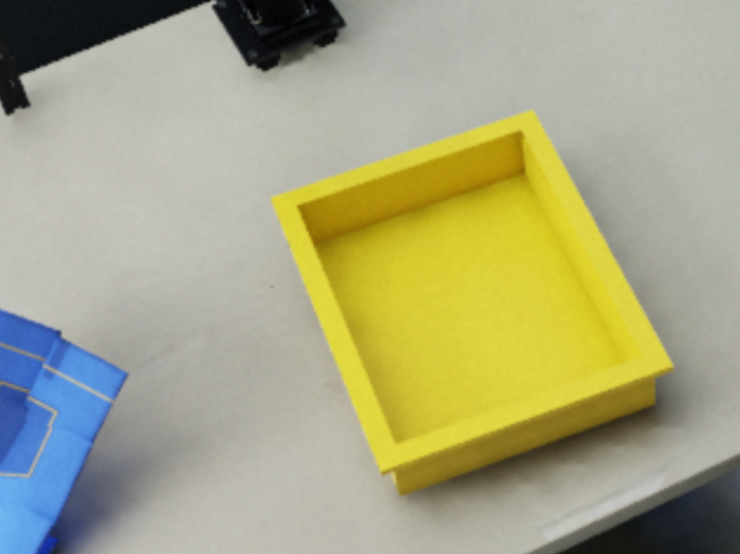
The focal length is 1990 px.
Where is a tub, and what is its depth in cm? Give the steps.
Position in the image: (496, 310)
Edge pixels: (332, 353), (605, 243)
Span in pixels = √((605 - 332)² + (353 - 243)²) = 294 px
True span ≈ 29.0 cm
Depth = focal length × true span / span in pixels = 1990 × 29.0 / 294 = 196.3 cm
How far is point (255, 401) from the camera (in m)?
1.975
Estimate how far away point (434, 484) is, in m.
1.892
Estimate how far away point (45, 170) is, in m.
2.208
